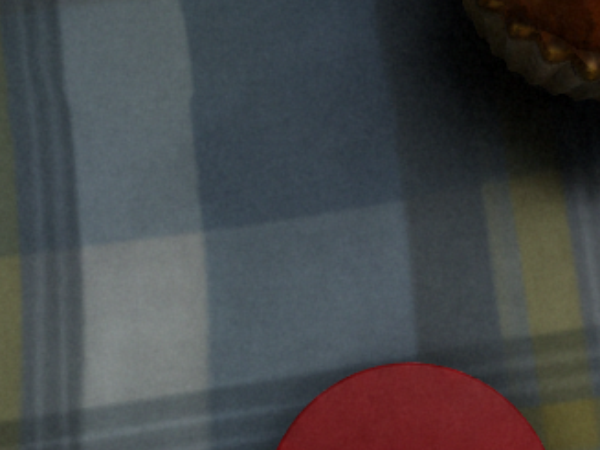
[request] i need the depth for the surface at (232, 123)
[mm]
[reply] 137
[request] The surface at (85, 219) is how far from the camera? [mm]
[reply] 135
[request] Could you estimate how far the surface at (26, 305) is from the camera? [mm]
[reply] 132
[request] Please tell me the depth of the surface at (217, 388) as seen from the camera. [mm]
[reply] 127
[request] Tell me how far it is between the surface at (413, 193) and the surface at (26, 305). [mm]
[reply] 65
[request] What's the camera's distance to the surface at (578, 184)? [mm]
[reply] 133
